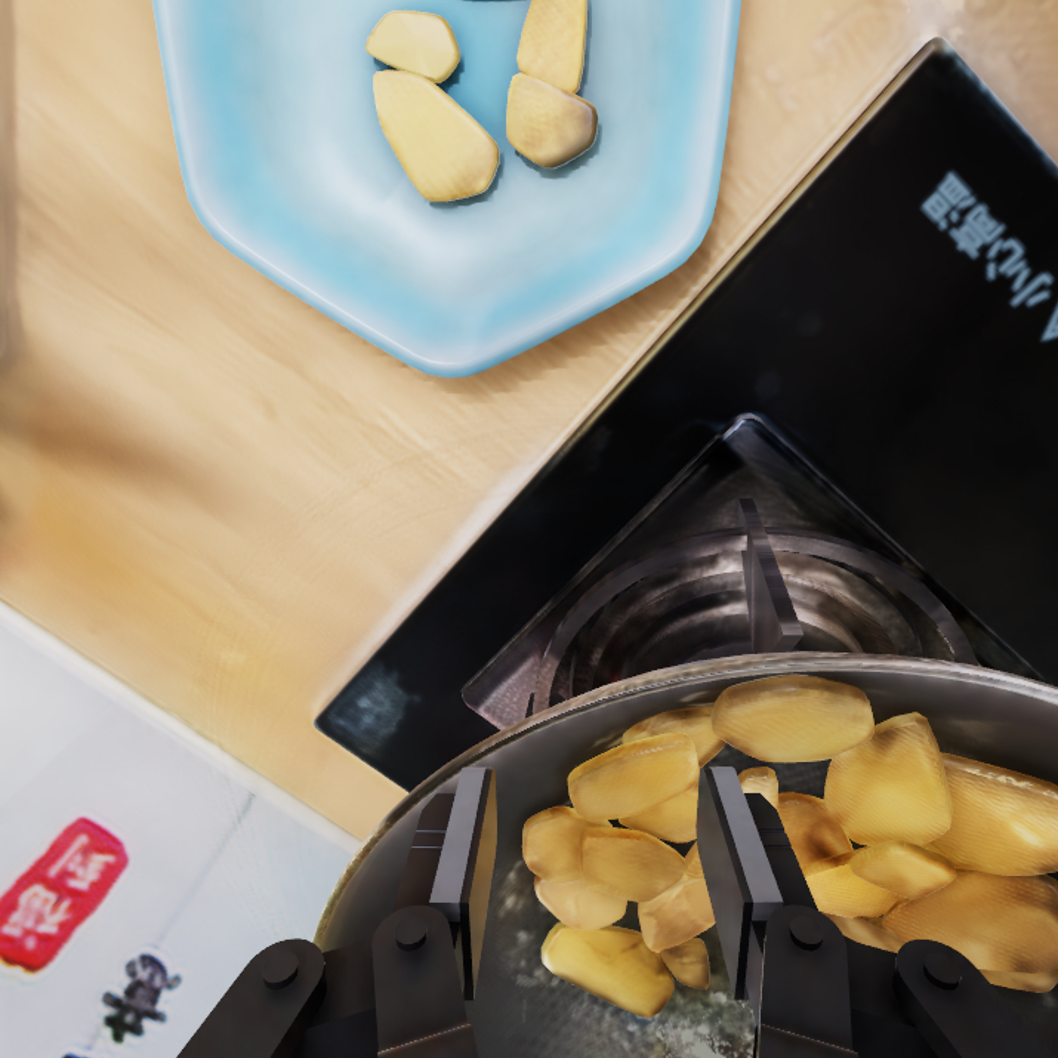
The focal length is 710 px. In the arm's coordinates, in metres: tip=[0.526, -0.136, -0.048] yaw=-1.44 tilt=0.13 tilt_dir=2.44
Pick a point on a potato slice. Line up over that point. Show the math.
Potato slice: at (688, 910)
Where the gripper would land: (606, 703)
Offset right in the image ≈ 0.038 m
Offset up in the image ≈ -0.173 m
Image right, in the arm's axes = (cos(yaw), sin(yaw)) = (cos(-1.44), sin(-1.44)) = (0.130, -0.991)
Image up, in the arm's axes = (-sin(yaw), cos(yaw)) = (0.991, 0.130)
Move = offset right × image right + offset up × image up = 0.038 × (0.130, -0.991) + (-0.173) × (0.991, 0.130) = (-0.167, -0.060) m
Goal = tip + move = (0.526, -0.136) + (-0.167, -0.060) = (0.359, -0.196) m
Distance to move = √((-0.167)² + (-0.060)²) = 0.177 m
Lined up before the move (within 0.02 m)? 0.177 ≥ 0.02, so no
